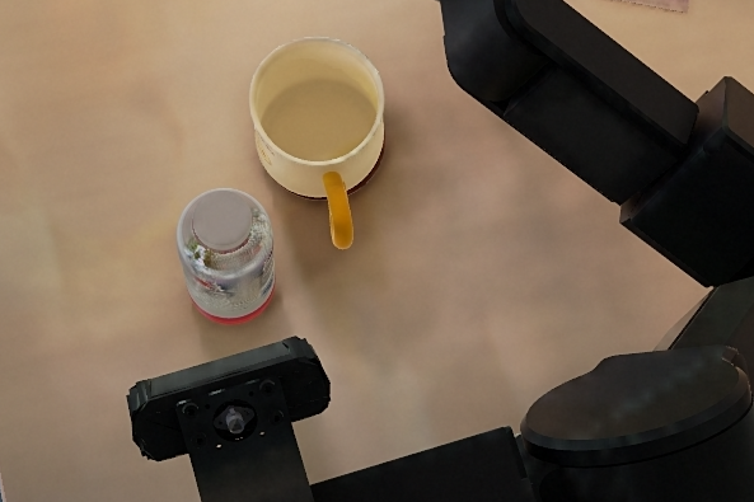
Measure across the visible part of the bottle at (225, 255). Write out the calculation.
True size ~ 6.4 cm
Endpoints: (180, 259), (274, 252)
Size in the image = sqrt((274 - 180)**2 + (259 - 252)**2) = 94 px
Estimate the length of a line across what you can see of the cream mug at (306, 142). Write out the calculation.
True size ~ 9.1 cm
Endpoints: (255, 142), (382, 142)
Size in the image = 382 - 255 = 127 px
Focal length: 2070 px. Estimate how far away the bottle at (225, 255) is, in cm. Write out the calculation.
Depth = focal length * true size / size in the image = 2070 * 6.4 / 94 = 140.9 cm
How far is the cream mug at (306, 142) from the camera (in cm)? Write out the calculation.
Depth = focal length * true size / size in the image = 2070 * 9.1 / 127 = 148.3 cm
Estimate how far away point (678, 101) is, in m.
1.341
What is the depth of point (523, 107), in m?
1.331
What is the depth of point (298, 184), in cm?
149.8
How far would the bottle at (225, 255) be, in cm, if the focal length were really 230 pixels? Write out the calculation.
Depth = focal length * true size / size in the image = 230 * 6.4 / 94 = 15.7 cm
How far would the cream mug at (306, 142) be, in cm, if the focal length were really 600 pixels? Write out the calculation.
Depth = focal length * true size / size in the image = 600 * 9.1 / 127 = 43.0 cm
